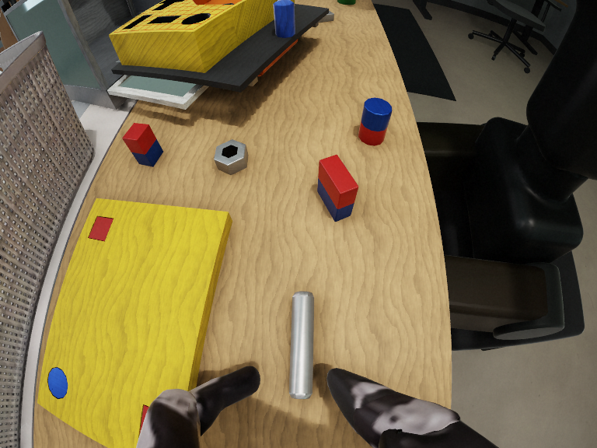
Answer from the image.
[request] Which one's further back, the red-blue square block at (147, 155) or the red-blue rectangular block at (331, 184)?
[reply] the red-blue square block
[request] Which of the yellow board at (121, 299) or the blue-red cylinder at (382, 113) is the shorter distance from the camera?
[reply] the yellow board
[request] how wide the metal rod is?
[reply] about 11 millimetres
